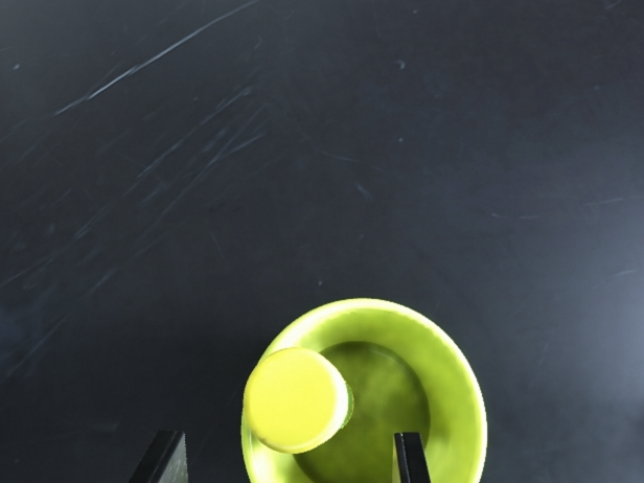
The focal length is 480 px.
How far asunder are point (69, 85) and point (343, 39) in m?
0.196

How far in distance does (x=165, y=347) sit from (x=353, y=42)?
24.2cm

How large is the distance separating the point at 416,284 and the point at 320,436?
153mm

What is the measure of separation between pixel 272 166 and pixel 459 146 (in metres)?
0.124

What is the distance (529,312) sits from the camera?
10.78 inches

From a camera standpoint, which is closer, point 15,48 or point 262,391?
point 262,391

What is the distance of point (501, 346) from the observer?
268mm

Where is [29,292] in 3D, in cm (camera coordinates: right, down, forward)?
(-17.1, 2.9, 29.1)

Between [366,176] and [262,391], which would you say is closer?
[262,391]

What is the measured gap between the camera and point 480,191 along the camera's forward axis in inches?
11.78

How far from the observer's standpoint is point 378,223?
0.295 meters

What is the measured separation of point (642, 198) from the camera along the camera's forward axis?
0.293 m

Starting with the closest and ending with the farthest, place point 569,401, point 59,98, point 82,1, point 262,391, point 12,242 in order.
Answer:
1. point 262,391
2. point 569,401
3. point 12,242
4. point 59,98
5. point 82,1

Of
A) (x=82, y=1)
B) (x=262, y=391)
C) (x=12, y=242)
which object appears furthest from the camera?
(x=82, y=1)

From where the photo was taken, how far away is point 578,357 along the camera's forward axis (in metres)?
0.265

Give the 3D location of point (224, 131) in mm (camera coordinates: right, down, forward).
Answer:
(-65, -74, 321)

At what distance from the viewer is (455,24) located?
13.50 inches

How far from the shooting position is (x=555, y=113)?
1.035ft

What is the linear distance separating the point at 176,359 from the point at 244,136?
5.75 inches

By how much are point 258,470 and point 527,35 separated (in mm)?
334

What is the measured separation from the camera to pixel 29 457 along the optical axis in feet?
0.859

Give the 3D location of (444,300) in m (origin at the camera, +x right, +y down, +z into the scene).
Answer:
(0.072, 0.034, 0.278)

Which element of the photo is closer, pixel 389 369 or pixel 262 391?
pixel 262 391
